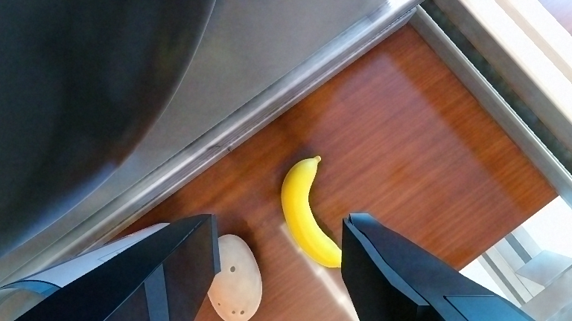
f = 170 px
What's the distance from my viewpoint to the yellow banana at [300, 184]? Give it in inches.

4.8

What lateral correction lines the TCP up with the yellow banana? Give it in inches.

right: 0.5

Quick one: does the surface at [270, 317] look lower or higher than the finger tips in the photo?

lower

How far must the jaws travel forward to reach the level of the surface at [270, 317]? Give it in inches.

2.3

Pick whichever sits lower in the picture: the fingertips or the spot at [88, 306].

the spot at [88, 306]

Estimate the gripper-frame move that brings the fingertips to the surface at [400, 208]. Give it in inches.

right: 4.1 / down: 0.8 / forward: 3.0

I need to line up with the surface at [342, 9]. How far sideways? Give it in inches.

right: 1.4

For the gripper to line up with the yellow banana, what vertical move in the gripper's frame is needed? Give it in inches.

up: 0.3

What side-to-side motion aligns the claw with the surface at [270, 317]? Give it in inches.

left: 0.4

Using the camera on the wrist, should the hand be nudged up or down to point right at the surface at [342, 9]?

up

